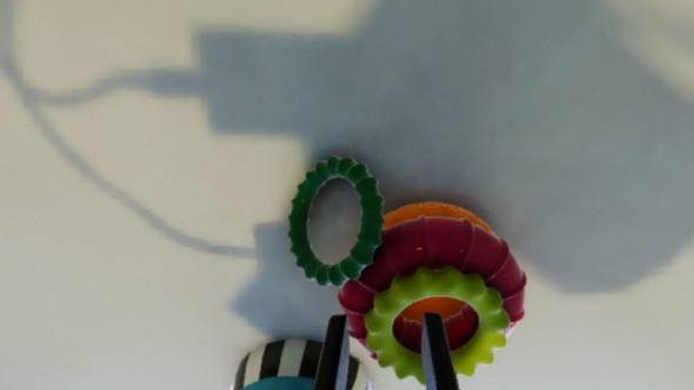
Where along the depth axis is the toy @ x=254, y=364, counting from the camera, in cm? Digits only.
20.7
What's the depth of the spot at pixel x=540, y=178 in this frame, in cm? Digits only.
14.3
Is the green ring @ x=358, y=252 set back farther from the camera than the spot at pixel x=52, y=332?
no
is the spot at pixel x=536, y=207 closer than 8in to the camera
yes
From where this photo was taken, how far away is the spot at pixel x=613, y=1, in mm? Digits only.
108
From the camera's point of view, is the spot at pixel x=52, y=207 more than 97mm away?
yes
